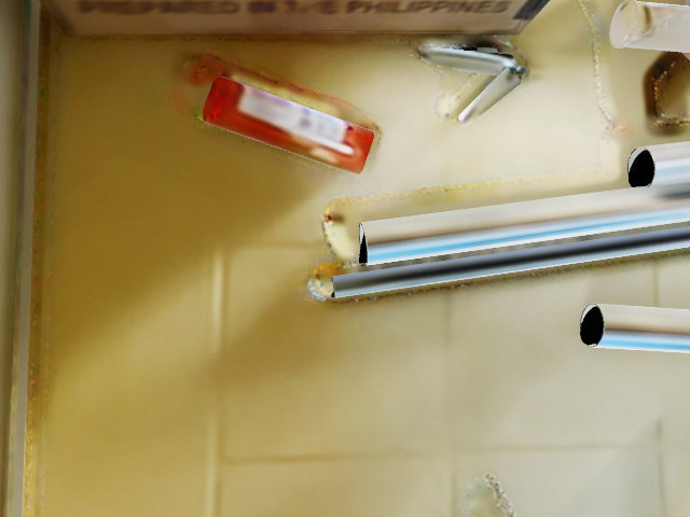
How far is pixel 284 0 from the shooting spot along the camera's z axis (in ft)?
0.774

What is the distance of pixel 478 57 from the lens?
0.273m

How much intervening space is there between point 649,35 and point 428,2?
0.375 ft

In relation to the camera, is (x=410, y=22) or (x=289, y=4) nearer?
(x=289, y=4)

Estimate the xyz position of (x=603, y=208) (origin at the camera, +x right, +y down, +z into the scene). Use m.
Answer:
(0.121, -0.023, 0.260)

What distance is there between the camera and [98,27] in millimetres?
251

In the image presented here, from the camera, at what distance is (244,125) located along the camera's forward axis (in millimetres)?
255

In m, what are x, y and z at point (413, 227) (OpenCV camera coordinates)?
(0.031, -0.014, 0.251)

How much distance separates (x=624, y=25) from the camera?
271 millimetres

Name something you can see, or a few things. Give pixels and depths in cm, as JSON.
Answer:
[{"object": "thick long silver pole", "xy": [566, 214], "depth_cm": 25.8}, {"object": "silver nail clipper", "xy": [480, 63], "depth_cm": 27.3}, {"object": "small red box", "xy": [265, 117], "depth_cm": 25.7}, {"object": "short silver pole", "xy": [660, 165], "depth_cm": 26.2}, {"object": "thin long silver pole", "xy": [478, 266], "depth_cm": 26.4}]

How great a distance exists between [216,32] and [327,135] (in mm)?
72

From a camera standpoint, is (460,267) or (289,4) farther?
(460,267)

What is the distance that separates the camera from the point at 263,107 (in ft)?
0.842

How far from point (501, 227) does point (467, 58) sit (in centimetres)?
8.7

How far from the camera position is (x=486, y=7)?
25.1 centimetres

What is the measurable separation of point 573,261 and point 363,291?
104mm

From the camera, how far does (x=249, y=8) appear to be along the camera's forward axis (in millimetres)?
241
